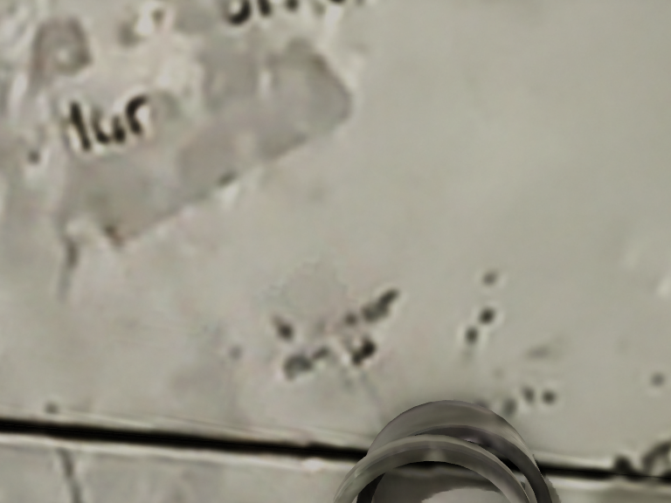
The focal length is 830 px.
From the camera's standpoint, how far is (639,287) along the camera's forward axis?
0.123 metres

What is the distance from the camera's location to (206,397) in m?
0.130

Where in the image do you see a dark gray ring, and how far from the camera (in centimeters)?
(487, 433), 11.2 centimeters

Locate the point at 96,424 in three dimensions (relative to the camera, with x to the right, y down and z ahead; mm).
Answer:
(-38, 27, 132)

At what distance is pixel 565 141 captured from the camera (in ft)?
0.404

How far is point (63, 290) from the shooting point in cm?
13.1

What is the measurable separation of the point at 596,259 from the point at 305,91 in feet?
0.168

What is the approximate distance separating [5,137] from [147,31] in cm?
2.8

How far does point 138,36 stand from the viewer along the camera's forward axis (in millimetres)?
128

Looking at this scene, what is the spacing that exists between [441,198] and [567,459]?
1.76 inches

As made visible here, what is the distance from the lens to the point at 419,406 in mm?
126

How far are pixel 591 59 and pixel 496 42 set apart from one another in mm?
14

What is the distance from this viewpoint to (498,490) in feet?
0.417

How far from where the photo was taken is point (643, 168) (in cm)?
12.2

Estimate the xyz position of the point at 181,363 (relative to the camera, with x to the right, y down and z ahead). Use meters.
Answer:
(-0.024, 0.018, 0.130)
